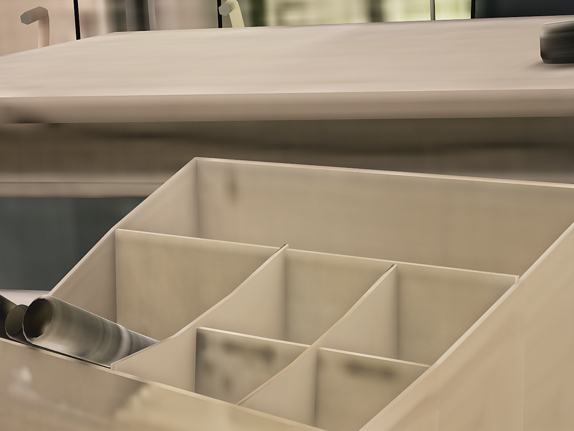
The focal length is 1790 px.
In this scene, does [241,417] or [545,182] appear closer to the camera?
[241,417]

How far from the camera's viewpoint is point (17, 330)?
69.8 cm

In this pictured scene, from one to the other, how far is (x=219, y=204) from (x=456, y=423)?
0.233m

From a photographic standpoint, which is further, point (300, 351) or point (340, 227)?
point (340, 227)

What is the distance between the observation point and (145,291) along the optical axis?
794 millimetres

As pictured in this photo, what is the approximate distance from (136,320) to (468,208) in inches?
6.41

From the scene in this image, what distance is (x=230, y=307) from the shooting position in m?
0.716

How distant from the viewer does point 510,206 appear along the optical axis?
725mm

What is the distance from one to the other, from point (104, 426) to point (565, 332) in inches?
7.02

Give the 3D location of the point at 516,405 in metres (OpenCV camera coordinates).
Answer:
(0.085, 0.070, 0.661)

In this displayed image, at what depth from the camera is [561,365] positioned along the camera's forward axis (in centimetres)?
68.0

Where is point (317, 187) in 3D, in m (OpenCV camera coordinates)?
(0.014, -0.012, 0.793)

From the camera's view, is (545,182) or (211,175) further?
(211,175)

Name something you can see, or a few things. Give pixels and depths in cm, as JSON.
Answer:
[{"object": "thick marker", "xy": [94, 337], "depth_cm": 67.9}]

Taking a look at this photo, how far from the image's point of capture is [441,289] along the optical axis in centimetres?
68.0

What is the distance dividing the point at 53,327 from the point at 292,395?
0.092 m

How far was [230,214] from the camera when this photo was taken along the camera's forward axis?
830mm

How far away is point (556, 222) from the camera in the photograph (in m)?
0.712
